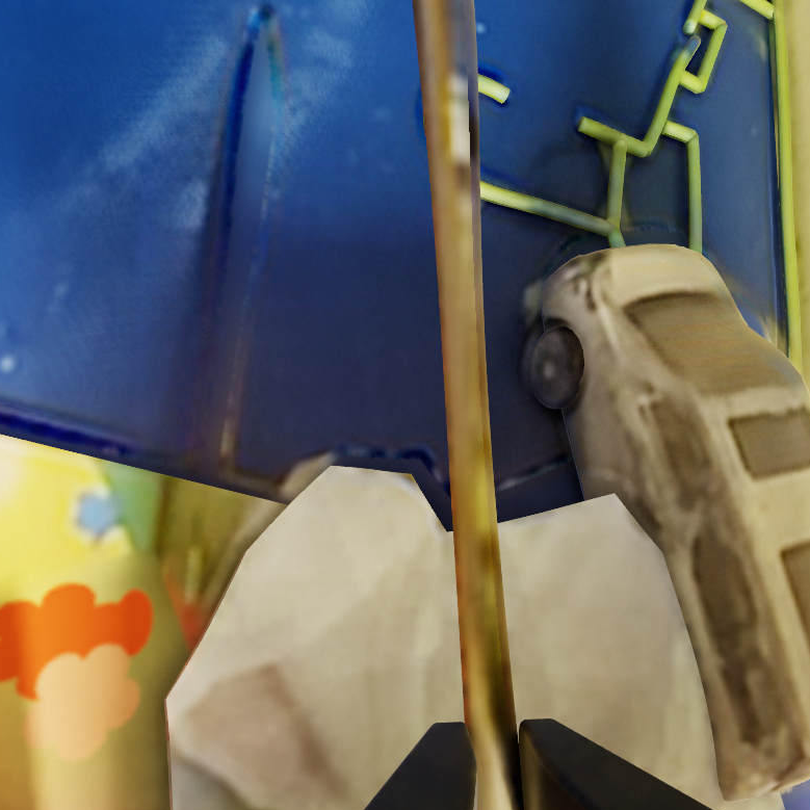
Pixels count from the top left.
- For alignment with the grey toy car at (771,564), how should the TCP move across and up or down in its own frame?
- You'd move 3.7 in to the right and 0.5 in down.
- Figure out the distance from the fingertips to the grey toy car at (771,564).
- About 6.3 in straight-line.
